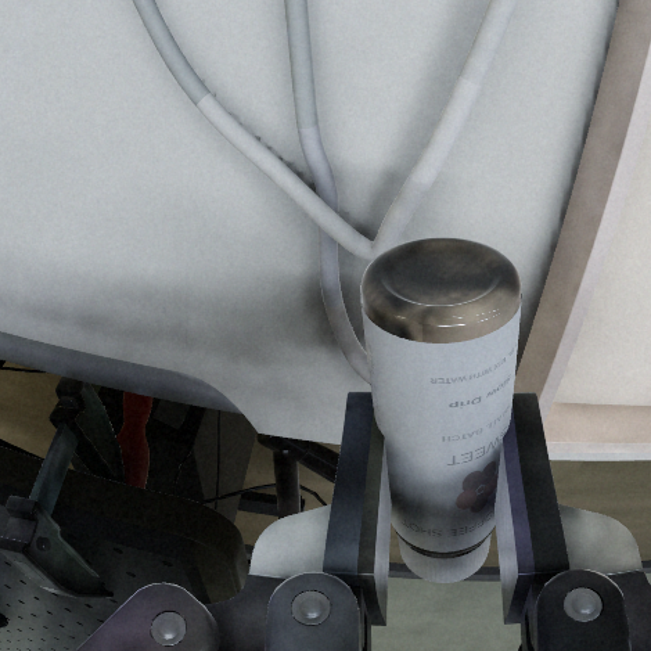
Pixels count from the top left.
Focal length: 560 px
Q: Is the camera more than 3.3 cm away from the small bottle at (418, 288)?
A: Yes.
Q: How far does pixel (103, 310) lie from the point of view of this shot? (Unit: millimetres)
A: Close to 253 mm.
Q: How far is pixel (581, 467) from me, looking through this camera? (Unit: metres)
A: Depth: 1.379 m.
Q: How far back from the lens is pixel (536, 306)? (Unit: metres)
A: Looks like 0.220 m.
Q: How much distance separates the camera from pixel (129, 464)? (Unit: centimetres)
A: Pixel (129, 464) sits about 38.1 cm away.
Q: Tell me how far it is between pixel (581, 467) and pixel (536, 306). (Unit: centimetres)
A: approx 136.4 cm
